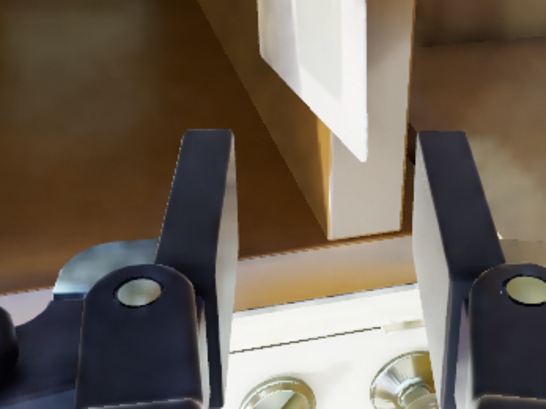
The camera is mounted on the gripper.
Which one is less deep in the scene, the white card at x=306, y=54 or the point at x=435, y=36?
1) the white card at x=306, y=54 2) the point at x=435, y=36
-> 1
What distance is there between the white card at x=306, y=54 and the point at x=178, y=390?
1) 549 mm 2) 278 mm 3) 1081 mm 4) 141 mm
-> 4
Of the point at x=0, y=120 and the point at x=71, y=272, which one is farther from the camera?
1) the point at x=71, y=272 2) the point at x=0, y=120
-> 2
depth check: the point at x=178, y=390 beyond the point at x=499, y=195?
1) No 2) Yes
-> 1
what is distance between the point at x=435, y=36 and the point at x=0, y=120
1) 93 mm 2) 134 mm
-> 2
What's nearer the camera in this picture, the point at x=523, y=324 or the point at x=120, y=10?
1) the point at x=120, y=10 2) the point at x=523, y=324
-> 2
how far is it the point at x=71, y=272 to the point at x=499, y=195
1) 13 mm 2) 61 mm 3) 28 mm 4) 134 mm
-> 4
